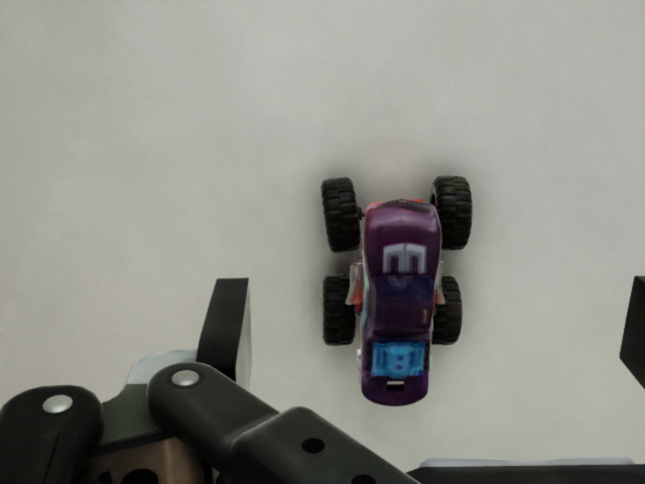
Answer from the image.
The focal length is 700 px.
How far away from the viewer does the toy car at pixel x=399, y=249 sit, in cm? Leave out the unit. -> 23.1
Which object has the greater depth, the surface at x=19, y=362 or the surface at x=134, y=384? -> surface at x=19, y=362
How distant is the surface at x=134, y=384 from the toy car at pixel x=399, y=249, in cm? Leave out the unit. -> 12.9
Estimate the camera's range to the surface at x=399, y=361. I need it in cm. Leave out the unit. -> 24.7
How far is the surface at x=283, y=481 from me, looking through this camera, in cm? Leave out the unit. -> 8.3
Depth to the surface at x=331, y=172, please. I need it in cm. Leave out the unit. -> 26.7
